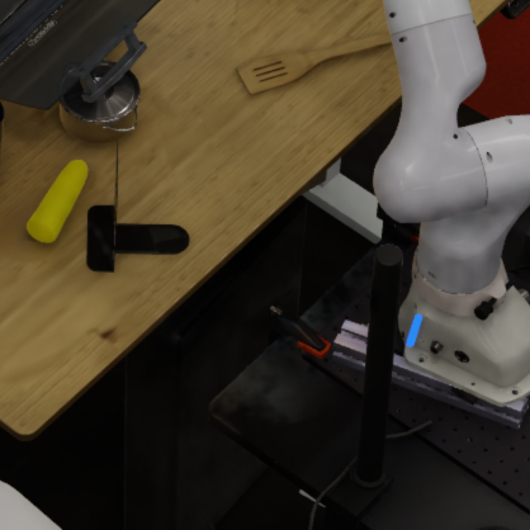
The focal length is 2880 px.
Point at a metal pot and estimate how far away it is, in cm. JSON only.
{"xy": [91, 129], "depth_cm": 416.5}
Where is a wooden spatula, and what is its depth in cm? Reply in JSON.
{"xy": [289, 70], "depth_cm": 425.8}
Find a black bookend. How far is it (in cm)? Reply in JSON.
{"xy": [154, 236], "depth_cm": 407.3}
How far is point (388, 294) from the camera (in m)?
3.550
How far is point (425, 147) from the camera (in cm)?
369.0
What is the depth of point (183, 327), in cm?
417.5
